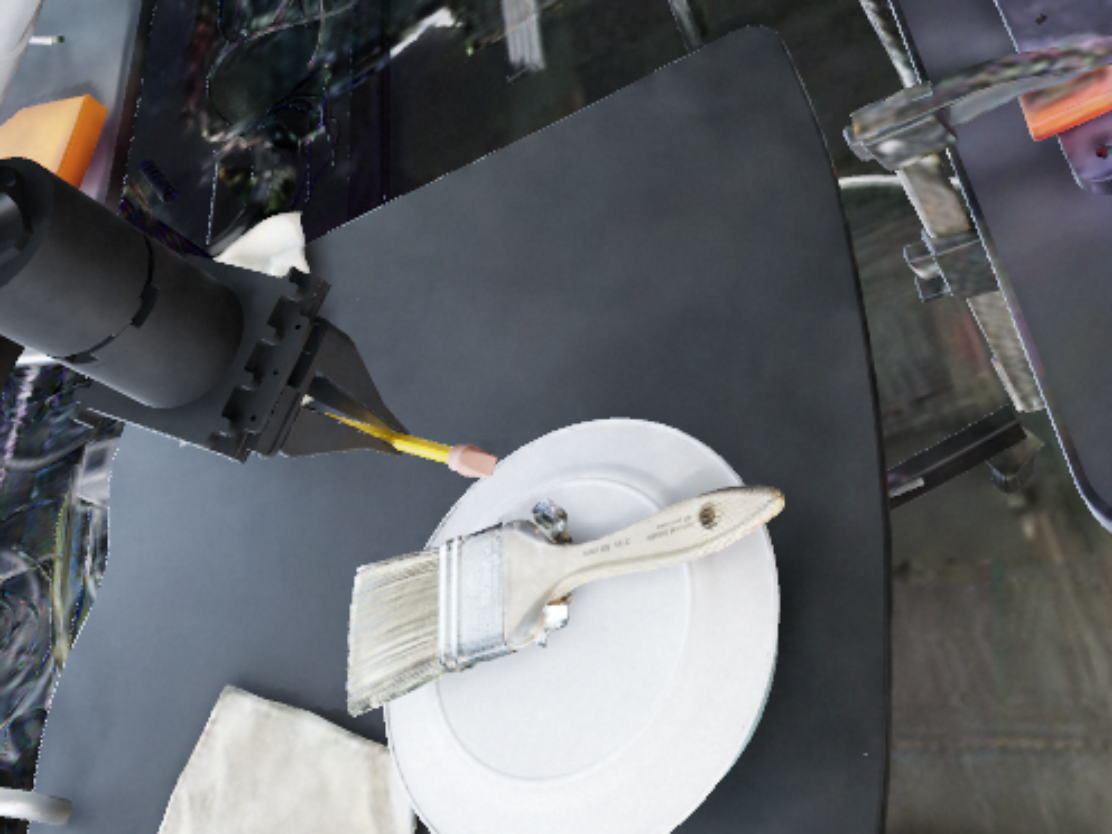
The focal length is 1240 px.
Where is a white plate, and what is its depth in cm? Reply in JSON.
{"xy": [595, 729], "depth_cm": 48.3}
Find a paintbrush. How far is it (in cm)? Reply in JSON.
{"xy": [429, 635], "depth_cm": 52.5}
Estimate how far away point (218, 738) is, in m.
0.662
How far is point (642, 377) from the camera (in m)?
0.665
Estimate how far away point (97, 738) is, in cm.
70.8
